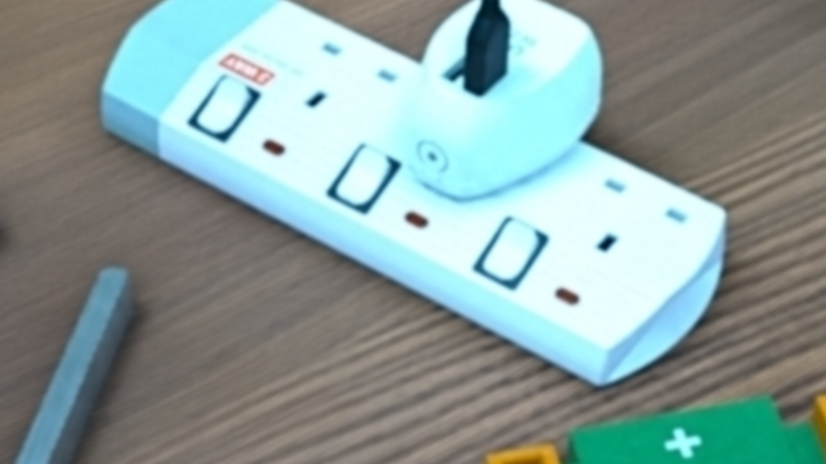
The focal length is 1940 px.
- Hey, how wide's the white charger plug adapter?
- 5.6 cm.
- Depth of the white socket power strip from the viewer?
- 57.1 cm.
